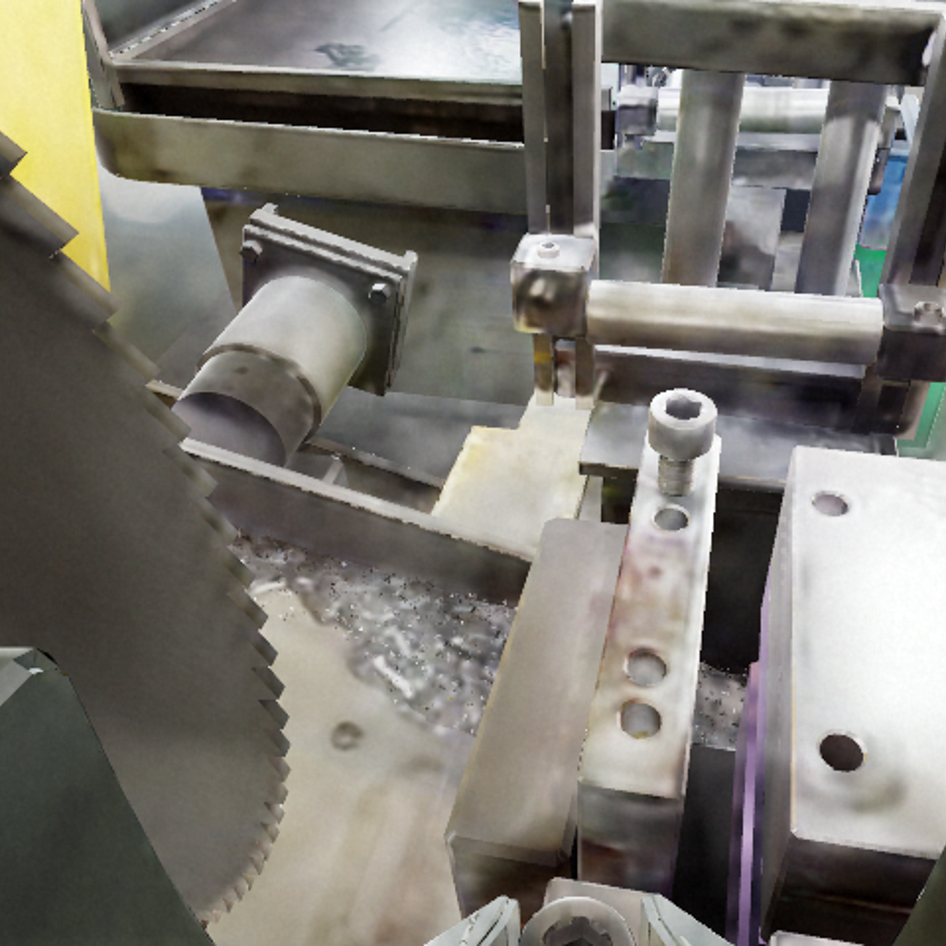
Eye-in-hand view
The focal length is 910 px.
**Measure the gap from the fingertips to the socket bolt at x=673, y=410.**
About 123 mm.

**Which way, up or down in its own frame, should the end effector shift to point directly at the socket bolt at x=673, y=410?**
Up.

